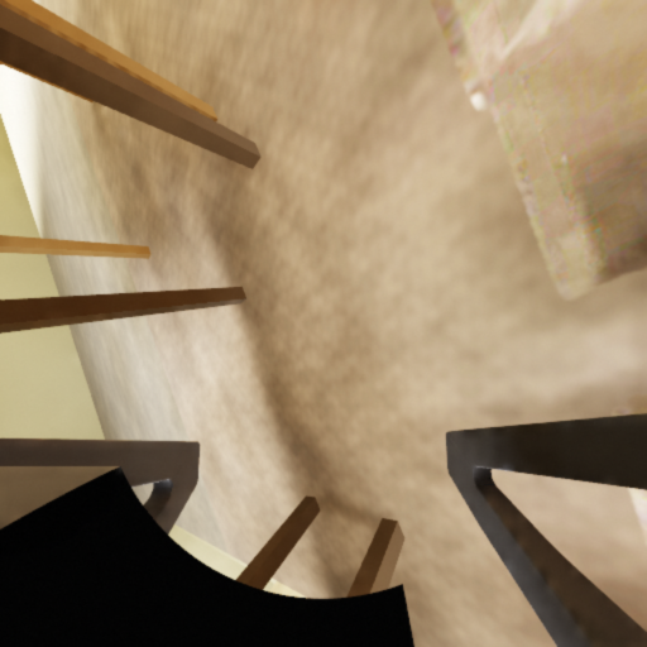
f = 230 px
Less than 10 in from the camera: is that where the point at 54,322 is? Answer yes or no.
No
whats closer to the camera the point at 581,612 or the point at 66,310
The point at 581,612
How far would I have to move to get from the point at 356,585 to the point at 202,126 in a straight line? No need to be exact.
54 in
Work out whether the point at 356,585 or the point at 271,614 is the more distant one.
The point at 356,585
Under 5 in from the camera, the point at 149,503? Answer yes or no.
Yes
